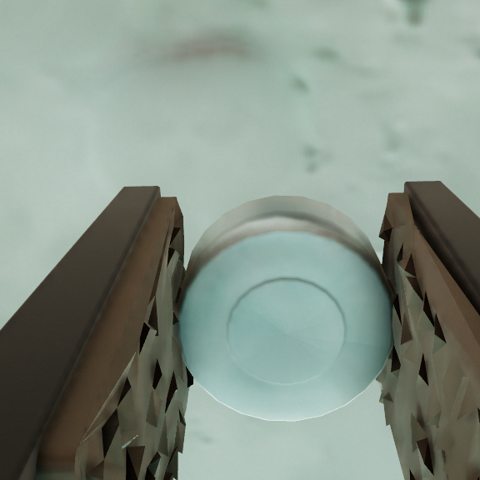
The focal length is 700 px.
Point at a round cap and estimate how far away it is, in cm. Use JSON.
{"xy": [284, 282], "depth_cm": 6.9}
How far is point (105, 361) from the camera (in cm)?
4.4
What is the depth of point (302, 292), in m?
0.07
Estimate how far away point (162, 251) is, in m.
0.06
